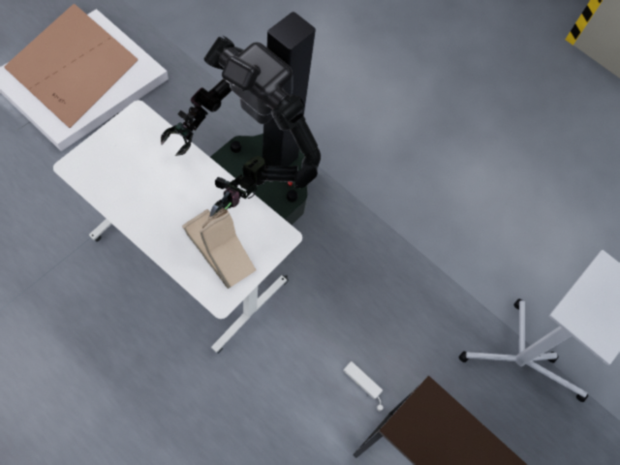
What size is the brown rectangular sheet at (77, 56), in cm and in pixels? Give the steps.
Actual size ≈ 67.1 cm
Edge pixels: (36, 97), (104, 30)
Size in pixels = √((104 - 36)² + (97 - 30)²) = 95 px
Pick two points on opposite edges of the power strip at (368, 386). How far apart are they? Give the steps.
Actual size ≈ 27.2 cm
Edge pixels: (348, 364), (380, 400)
Size in pixels = √((380 - 348)² + (400 - 364)²) = 48 px
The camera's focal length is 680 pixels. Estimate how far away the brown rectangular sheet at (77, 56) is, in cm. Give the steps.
Distance from the camera = focal length · actual size / size in pixels = 680 · 67.1 / 95 = 480.3 cm
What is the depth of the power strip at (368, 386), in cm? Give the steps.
Distance from the camera = focal length · actual size / size in pixels = 680 · 27.2 / 48 = 385.3 cm
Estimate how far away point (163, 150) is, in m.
3.55
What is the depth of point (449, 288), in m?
4.22
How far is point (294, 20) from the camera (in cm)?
314.5
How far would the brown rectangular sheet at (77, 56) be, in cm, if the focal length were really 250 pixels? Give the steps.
Distance from the camera = focal length · actual size / size in pixels = 250 · 67.1 / 95 = 176.6 cm
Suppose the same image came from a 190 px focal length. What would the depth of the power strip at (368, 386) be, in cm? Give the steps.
Distance from the camera = focal length · actual size / size in pixels = 190 · 27.2 / 48 = 107.7 cm
